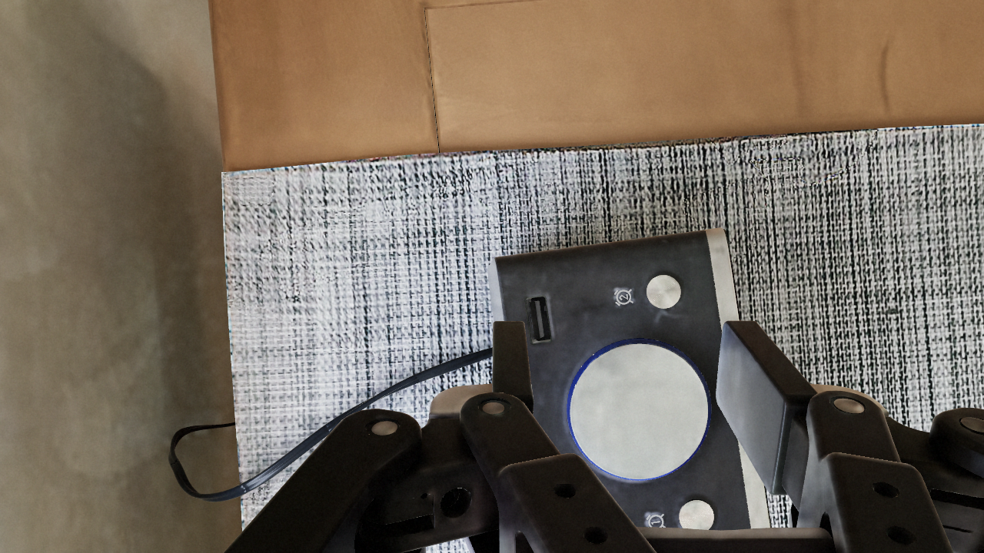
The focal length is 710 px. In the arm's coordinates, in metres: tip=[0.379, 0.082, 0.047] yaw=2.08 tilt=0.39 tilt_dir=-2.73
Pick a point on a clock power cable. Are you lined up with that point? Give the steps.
Clock power cable: at (454, 362)
Where the gripper would land: (593, 348)
Offset right in the picture ≈ -0.040 m
Offset up in the picture ≈ -0.008 m
Picture right, in the arm's axes = (cos(yaw), sin(yaw)) = (cos(2.08), sin(2.08)) = (-0.487, 0.873)
Picture up, in the arm's axes = (-sin(yaw), cos(yaw)) = (-0.873, -0.487)
Move = offset right × picture right + offset up × picture up = -0.040 × (-0.487, 0.873) + (-0.008) × (-0.873, -0.487) = (0.026, -0.031) m
New position = tip + move = (0.379, 0.082) + (0.026, -0.031) = (0.405, 0.051) m
Distance to move = √(0.026² + (-0.031)²) = 0.040 m
Lined up (within 0.02 m)? 0.040 ≥ 0.02, so no
